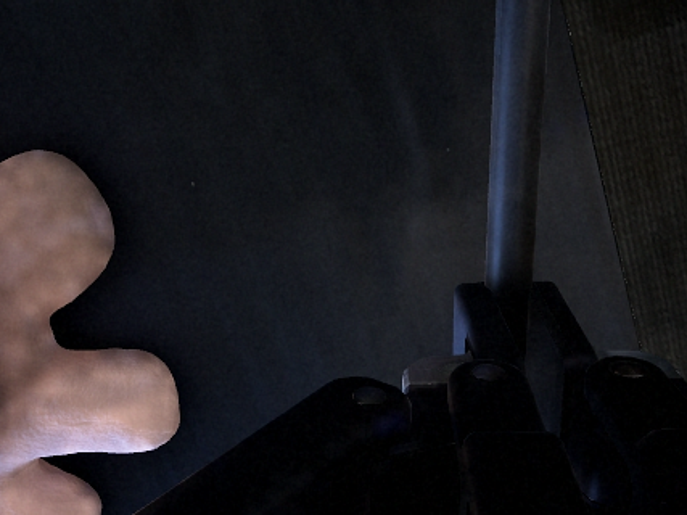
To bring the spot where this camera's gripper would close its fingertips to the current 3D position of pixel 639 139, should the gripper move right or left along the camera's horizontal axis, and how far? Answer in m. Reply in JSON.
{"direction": "right", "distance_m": 0.314}

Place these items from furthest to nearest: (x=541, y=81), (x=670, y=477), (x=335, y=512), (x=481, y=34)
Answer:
(x=481, y=34) → (x=541, y=81) → (x=335, y=512) → (x=670, y=477)

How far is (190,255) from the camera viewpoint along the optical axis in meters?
0.25

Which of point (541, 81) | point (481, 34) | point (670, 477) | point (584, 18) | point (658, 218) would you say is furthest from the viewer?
point (658, 218)

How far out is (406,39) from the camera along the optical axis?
0.23 meters

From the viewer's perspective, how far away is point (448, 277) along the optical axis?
0.816 ft

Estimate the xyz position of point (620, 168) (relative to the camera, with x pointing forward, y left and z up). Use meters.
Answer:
(0.974, -0.328, 0.106)

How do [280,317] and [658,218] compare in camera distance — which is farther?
[658,218]

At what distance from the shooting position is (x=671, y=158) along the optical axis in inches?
38.14

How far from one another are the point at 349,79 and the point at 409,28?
2.1cm

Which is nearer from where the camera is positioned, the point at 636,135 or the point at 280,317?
the point at 280,317

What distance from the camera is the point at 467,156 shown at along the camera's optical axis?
0.24 meters

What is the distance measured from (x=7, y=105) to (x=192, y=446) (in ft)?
0.40

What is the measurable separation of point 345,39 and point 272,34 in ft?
0.07

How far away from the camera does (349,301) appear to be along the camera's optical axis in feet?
0.83

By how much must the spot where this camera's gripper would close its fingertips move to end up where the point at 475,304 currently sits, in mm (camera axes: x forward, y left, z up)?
(-16, 8, 5)

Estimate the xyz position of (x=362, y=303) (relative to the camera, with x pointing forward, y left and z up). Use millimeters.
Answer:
(252, -6, -14)

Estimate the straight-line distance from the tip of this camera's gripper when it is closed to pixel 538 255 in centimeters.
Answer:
8.3

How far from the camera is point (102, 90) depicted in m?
0.23

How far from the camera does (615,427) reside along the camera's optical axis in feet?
0.36

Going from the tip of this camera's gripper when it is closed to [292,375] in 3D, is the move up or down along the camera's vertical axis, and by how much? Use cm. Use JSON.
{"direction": "down", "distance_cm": 2.4}

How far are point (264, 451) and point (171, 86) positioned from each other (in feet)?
0.50

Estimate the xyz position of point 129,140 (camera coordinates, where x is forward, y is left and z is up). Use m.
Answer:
(0.237, 0.062, 0.034)

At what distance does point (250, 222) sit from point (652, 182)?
83.8 cm

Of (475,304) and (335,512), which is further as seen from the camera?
(475,304)

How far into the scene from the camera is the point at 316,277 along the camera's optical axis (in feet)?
0.82

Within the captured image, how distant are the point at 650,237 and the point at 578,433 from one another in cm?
93.7
